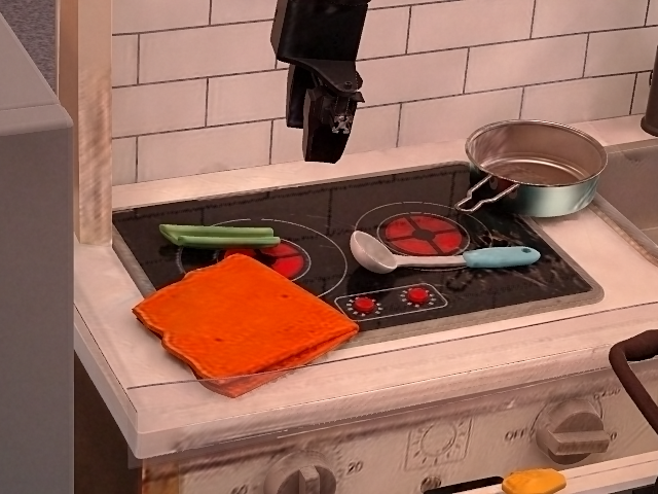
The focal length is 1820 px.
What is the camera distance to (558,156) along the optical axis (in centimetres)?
129.8

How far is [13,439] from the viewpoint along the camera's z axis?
0.783 m

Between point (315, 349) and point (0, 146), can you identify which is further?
point (315, 349)

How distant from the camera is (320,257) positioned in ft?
3.831

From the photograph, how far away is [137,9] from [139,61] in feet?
0.121

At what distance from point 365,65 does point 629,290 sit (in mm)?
253

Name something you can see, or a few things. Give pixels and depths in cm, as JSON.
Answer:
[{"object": "metal pan", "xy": [535, 174], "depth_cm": 128.5}, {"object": "grey spoon", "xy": [362, 249], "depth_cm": 113.8}, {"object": "orange square slab", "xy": [264, 309], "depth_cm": 109.6}, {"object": "oven knob", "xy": [576, 417], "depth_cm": 112.0}]

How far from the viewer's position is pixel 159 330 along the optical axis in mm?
1068

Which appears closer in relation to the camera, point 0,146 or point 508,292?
point 0,146

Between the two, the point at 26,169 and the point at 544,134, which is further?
the point at 544,134

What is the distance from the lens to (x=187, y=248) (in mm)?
1166

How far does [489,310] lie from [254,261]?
151 millimetres

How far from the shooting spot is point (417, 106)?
131.1cm

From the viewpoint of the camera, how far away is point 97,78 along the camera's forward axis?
1.111 meters

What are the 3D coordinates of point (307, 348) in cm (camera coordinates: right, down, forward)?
(-1.2, 5.9, 106.4)

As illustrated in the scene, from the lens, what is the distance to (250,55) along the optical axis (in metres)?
1.234

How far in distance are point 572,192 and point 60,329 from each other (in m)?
0.541

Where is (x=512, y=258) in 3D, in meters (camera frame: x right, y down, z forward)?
(0.118, 0.008, 1.171)
